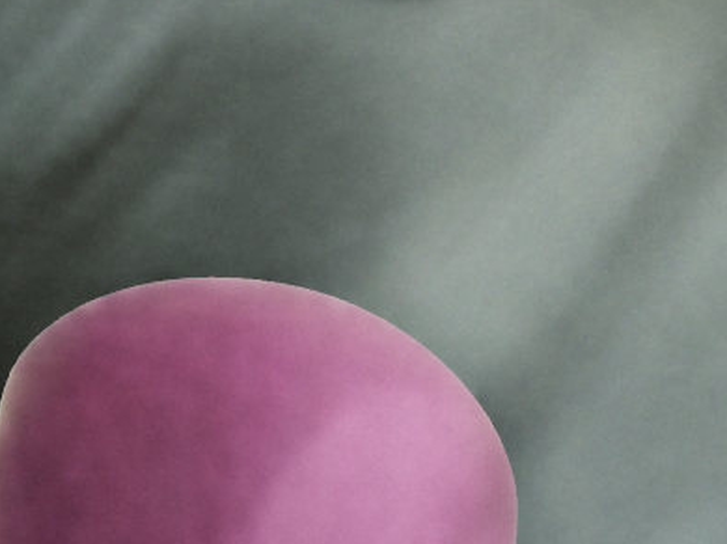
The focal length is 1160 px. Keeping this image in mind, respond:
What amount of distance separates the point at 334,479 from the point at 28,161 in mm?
77

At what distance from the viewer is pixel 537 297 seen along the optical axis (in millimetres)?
106

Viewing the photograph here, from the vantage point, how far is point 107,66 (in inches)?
5.25

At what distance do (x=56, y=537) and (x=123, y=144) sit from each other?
0.07 metres

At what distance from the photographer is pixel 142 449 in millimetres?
66

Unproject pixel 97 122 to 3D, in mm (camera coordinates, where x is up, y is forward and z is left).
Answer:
(16, 129, 29)

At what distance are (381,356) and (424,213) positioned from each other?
4.3 cm

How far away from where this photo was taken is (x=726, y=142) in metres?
0.11

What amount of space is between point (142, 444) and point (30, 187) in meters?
0.07

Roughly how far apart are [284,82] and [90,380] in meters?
0.06

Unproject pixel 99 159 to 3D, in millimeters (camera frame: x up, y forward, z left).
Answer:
(12, 126, 28)

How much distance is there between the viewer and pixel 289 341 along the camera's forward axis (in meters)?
0.07

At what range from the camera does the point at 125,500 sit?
6.5cm

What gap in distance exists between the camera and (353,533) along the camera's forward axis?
6.4cm

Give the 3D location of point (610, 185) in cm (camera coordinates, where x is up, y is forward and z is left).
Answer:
(0.8, 11.0, -2.3)

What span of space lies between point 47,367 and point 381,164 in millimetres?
52

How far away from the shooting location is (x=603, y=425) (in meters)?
0.10

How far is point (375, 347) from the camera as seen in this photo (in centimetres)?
7.3
